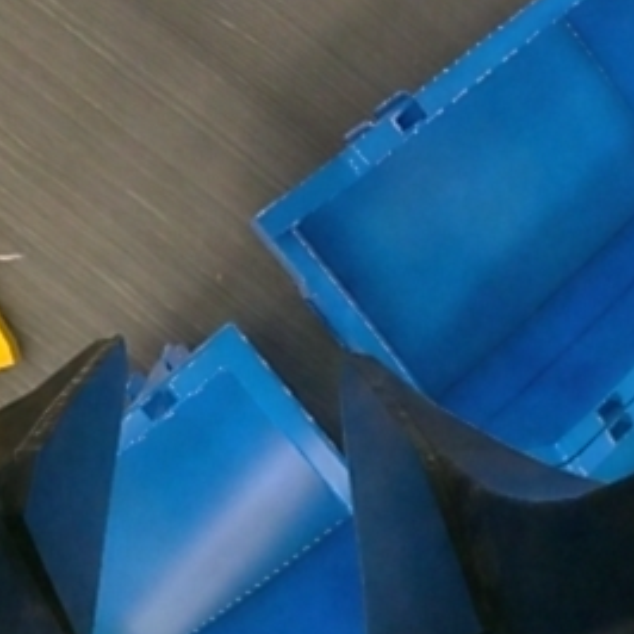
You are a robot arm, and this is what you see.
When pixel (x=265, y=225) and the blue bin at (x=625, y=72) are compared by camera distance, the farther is the blue bin at (x=625, y=72).
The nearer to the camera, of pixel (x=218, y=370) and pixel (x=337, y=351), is pixel (x=218, y=370).
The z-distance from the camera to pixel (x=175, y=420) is 35 cm.
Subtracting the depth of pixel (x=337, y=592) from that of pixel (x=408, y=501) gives -22 cm.
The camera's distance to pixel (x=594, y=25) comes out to 35 cm.
